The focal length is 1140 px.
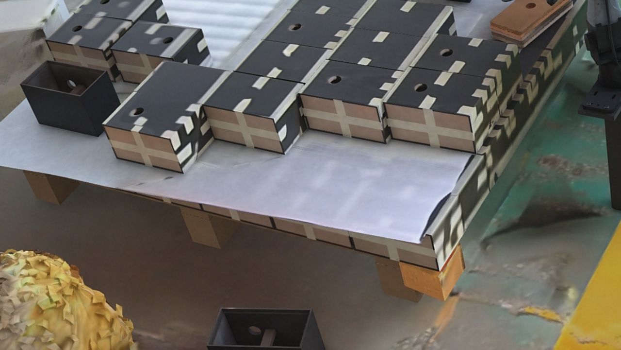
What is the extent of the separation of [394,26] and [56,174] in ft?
3.001

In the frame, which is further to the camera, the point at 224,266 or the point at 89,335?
the point at 224,266

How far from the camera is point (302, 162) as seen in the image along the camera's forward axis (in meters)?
2.661

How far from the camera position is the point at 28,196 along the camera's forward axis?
10.636ft

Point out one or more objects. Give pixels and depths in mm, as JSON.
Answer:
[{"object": "white sheet", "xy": [314, 188], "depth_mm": 2579}, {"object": "taped box", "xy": [265, 122], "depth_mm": 2654}]

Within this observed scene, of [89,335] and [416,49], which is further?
[416,49]

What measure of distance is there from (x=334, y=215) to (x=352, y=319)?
0.266 meters

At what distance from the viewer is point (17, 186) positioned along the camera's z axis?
328.9cm

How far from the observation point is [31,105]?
9.828ft

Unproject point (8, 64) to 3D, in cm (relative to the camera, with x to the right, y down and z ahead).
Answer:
(-90.8, -33.0, 343.5)

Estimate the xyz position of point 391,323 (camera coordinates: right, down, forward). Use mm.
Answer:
(182, 331, 2566)

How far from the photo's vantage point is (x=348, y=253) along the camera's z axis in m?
2.767

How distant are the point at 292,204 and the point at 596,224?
2.326 feet

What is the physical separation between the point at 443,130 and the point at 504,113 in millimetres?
180

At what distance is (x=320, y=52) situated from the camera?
2786mm

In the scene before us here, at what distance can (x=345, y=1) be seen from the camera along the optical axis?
2.940 metres

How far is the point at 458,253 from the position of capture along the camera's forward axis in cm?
251.0

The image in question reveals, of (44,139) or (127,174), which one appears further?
(44,139)
